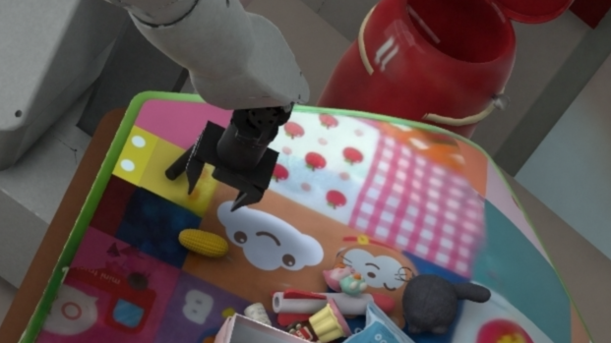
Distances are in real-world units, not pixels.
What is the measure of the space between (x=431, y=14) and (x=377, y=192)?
483 millimetres

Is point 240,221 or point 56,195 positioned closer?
point 240,221

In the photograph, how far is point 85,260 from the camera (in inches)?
91.49

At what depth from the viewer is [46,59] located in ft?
8.689

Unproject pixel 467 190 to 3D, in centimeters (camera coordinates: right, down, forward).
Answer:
(24.2, 2.8, 268.0)

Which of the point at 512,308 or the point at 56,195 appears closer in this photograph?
the point at 512,308

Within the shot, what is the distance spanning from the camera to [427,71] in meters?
2.784

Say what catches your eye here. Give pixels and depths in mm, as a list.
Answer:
- dark grey plush keyring (432, 299): 2419 mm
- yellow fluted toy (323, 324): 2357 mm
- yellow toy corn (218, 248): 2385 mm

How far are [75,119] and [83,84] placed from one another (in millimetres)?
58

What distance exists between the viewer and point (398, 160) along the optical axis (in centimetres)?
264.4

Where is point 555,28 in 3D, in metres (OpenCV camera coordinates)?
(0.448, -0.258, 3.232)

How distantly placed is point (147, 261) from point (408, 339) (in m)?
0.369

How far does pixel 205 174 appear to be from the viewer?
249.4cm

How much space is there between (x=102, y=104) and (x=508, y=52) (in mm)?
642

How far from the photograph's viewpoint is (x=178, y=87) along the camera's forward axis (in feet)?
8.778

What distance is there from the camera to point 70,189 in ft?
7.920

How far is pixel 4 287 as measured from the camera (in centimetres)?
287.0

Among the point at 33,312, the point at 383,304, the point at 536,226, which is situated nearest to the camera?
the point at 33,312
